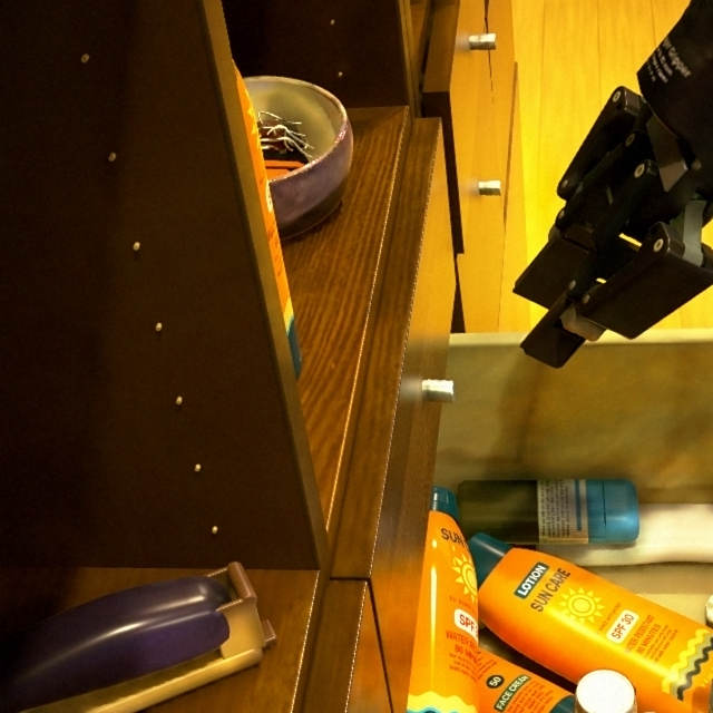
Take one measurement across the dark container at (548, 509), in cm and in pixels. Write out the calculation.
Actual size ≈ 4.3 cm
Edge pixels: (548, 479), (548, 543)
Size in pixels = 543 − 479 = 64 px
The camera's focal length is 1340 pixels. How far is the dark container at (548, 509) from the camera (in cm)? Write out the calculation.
Depth = focal length × actual size ÷ size in pixels = 1340 × 4.3 ÷ 64 = 90.0 cm
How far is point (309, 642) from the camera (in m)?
0.484
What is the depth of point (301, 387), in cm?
58.8
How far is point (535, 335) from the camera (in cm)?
61.1
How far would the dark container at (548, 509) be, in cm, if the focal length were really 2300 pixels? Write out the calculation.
Depth = focal length × actual size ÷ size in pixels = 2300 × 4.3 ÷ 64 = 154.5 cm
